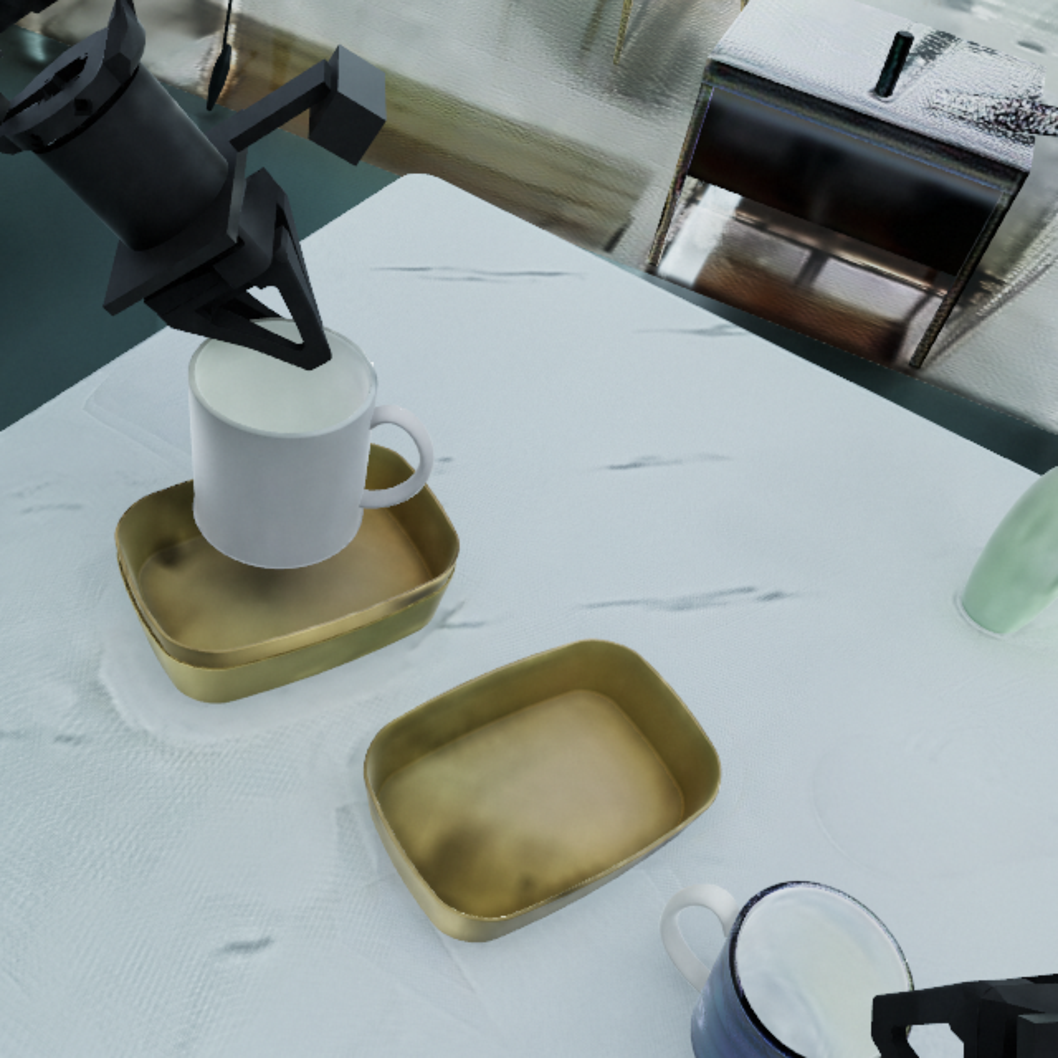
the gold container at column 521, row 754 physical width (centimeters) ... 12.5
